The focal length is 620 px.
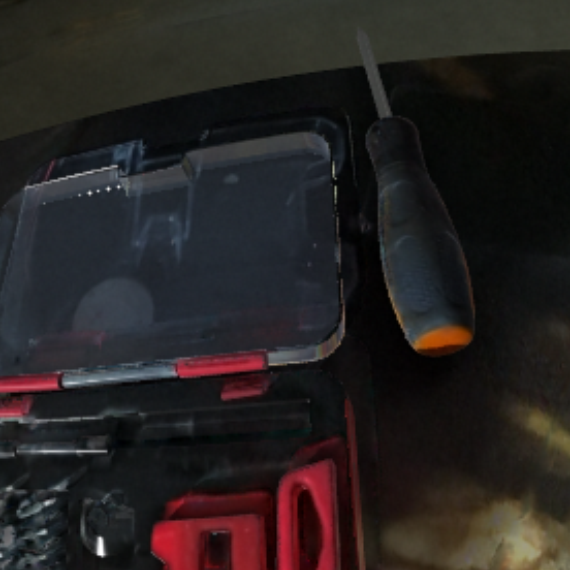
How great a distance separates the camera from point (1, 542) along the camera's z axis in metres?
0.196

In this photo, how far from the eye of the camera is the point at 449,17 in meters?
1.314

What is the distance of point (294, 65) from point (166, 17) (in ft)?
1.447

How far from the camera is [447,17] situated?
4.316 ft

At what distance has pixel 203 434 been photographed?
0.681 feet

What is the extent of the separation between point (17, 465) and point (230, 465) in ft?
0.283

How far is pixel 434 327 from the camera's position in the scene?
201 millimetres

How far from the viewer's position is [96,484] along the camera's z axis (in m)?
0.203

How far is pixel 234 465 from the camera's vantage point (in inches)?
7.73

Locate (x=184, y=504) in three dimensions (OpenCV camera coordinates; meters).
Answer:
(-0.034, 0.072, 0.194)

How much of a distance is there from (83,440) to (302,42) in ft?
4.298

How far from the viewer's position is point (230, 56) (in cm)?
138.4

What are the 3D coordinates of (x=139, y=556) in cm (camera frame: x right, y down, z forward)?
(-5.0, 9.0, 18.9)

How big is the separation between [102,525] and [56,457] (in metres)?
0.034
